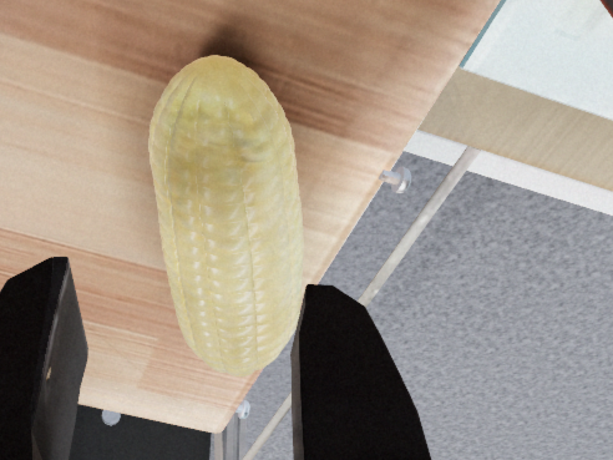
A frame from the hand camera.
Comparing how far the yellow corn at (227, 200) and the spot at (40, 441) are from the camera, the nearer is the spot at (40, 441).
Measured in 3D, the distance from the yellow corn at (227, 200) to the spot at (40, 441) is 5.7 centimetres.
The distance of the spot at (158, 196) from the spot at (185, 138) is about 1.9 centimetres.
The spot at (303, 328) sits 11.8 centimetres from the camera.
Looking at the spot at (525, 228) and the spot at (224, 127), what sits nearer the lens is the spot at (224, 127).
Measured from the camera, the spot at (290, 106) is 16.6 centimetres away.
